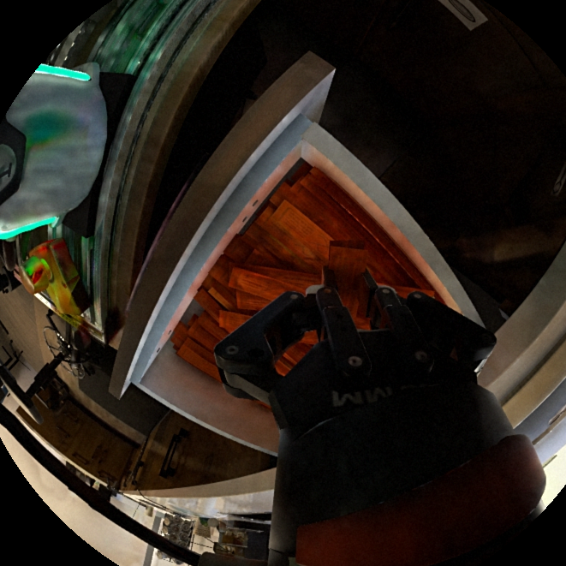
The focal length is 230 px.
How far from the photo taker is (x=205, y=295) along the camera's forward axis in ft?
0.862

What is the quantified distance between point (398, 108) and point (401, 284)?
906 mm

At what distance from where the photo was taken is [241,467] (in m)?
0.342

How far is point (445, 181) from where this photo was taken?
35.7 centimetres

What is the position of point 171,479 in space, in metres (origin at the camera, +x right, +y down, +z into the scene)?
(-0.421, 0.713, 0.562)

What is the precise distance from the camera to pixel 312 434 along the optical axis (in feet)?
0.149

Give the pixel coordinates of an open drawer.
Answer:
(285, 147)

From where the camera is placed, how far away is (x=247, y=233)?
224 mm

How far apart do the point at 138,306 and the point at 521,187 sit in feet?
1.370

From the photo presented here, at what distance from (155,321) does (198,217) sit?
12.2 cm

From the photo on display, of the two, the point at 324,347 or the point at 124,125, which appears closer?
the point at 324,347

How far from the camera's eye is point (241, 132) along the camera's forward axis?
109 millimetres

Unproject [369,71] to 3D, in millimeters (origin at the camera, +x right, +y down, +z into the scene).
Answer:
(332, -861, 613)

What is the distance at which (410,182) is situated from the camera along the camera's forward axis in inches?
19.48

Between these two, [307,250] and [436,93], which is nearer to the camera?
[307,250]

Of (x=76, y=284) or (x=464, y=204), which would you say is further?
(x=464, y=204)

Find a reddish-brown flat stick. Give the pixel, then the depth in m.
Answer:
(330, 217), 0.211 m

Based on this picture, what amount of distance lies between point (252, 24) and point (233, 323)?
42.5 cm

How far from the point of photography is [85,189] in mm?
155
